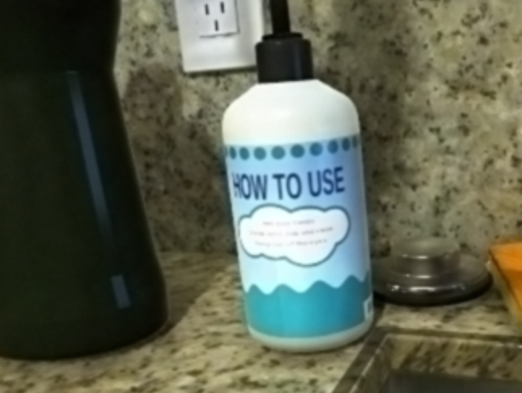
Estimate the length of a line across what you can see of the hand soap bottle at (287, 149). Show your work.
Physical size: about 6.5 cm
Edges: (225, 155), (361, 143)
Size in pixels = sqrt((361 - 225)^2 + (155 - 143)^2) = 137 px
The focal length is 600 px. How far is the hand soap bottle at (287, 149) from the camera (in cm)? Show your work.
Distance from the camera = focal length * physical size / size in pixels = 600 * 6.5 / 137 = 28.5 cm
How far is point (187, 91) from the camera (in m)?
0.452
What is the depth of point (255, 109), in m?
0.268
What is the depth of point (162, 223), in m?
0.491
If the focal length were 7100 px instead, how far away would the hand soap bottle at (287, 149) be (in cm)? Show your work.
Distance from the camera = focal length * physical size / size in pixels = 7100 * 6.5 / 137 = 336.9 cm
